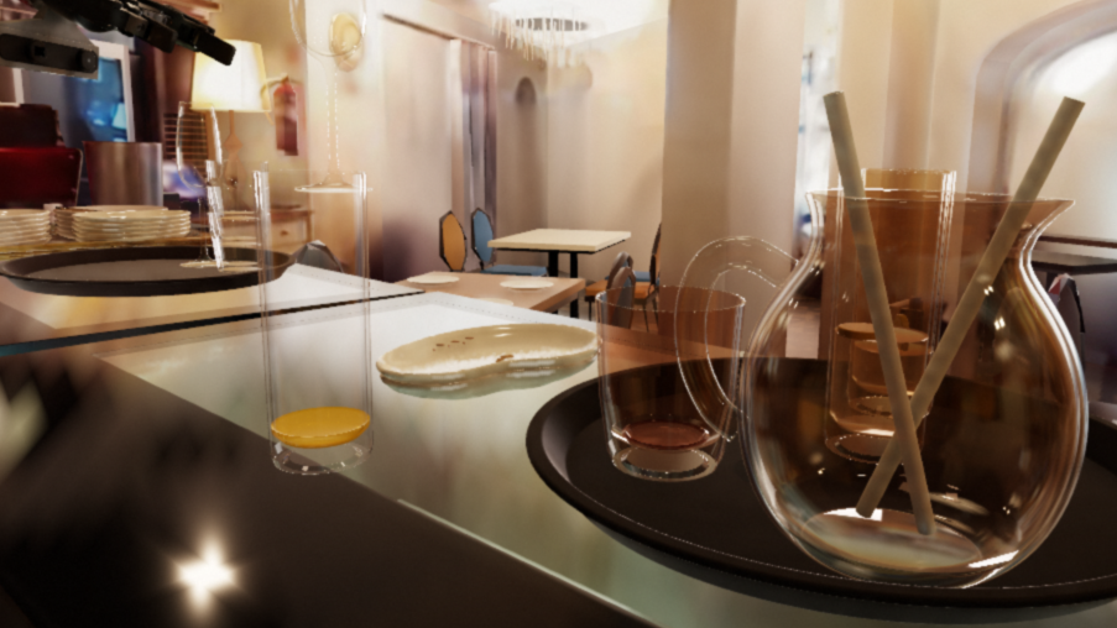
<question>the large round glass container or the kidney shaped plate at (483, 346) nearer to camera</question>
<answer>The large round glass container</answer>
<question>I'd like the distance from the camera to the tall glass at (317, 438).</question>
<answer>18.0 inches</answer>
<question>What would you say the width of the tall glass at (317, 438) is?</question>
<answer>2.3 inches</answer>
<question>Looking at this picture, how long is the tall glass at (317, 438)?</question>
<answer>6.6 inches</answer>
